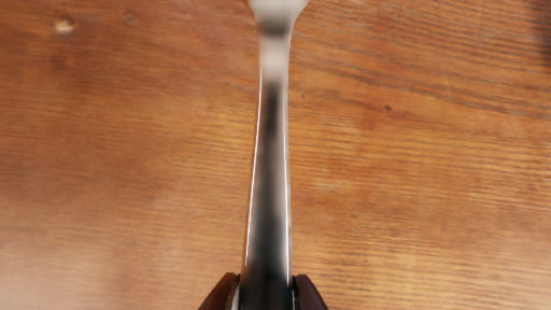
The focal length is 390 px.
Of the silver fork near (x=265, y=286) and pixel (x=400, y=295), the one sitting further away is pixel (x=400, y=295).
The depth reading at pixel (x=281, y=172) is 8.0 centimeters.
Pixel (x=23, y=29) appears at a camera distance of 15.0 centimeters.
